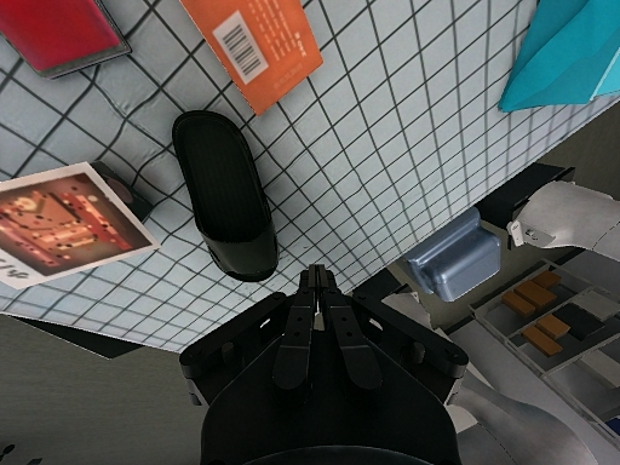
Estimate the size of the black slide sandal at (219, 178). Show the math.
True span ≈ 27.3 cm
Edge pixels: (197, 110), (254, 282)
Span in the image = √((254 − 197)² + (282 − 110)²) = 181 px
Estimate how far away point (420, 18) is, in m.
0.225
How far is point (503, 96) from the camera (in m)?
0.306
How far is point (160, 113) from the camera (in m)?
0.205
